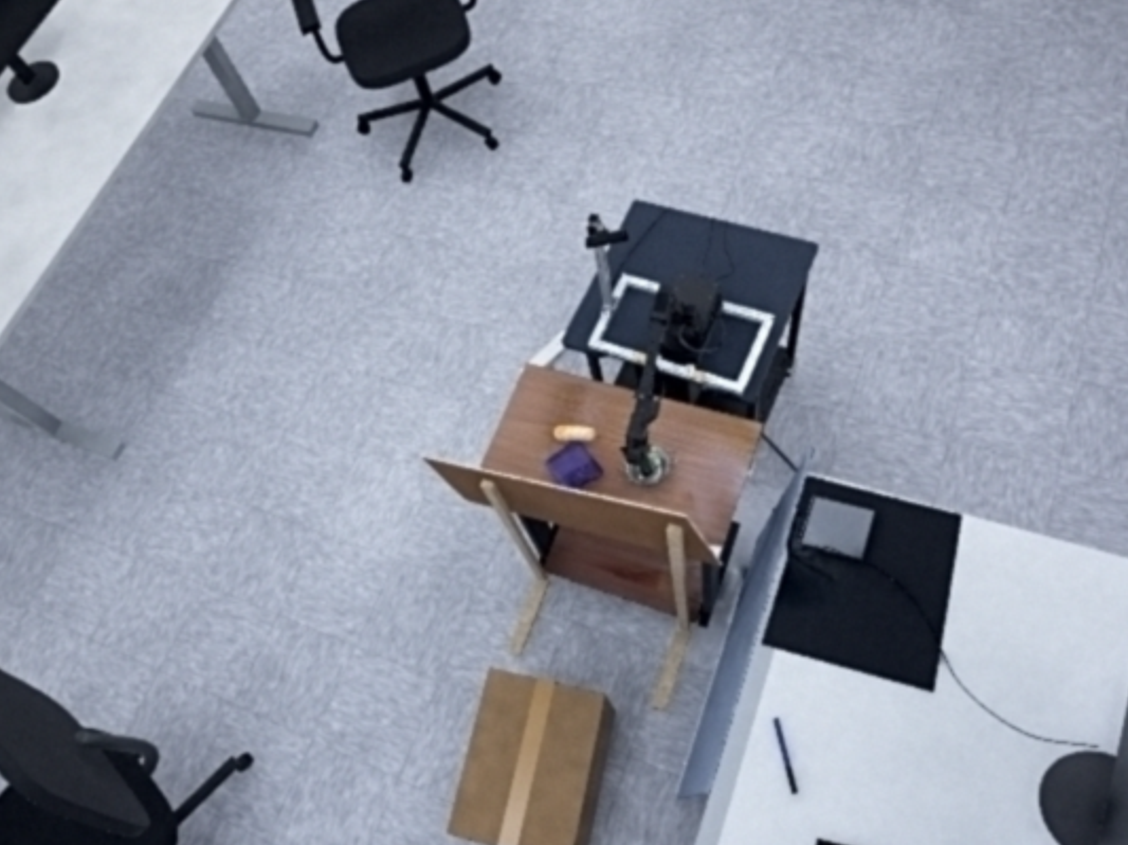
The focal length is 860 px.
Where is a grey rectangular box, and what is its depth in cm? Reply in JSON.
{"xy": [826, 517], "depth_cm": 184.0}
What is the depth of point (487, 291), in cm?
319.1
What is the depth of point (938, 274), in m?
2.852
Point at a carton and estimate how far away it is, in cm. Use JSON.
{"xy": [553, 782], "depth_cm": 215.5}
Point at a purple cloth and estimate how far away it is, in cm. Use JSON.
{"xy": [568, 464], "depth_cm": 202.6}
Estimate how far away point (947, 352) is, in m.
2.730
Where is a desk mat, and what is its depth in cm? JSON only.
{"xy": [841, 627], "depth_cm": 175.5}
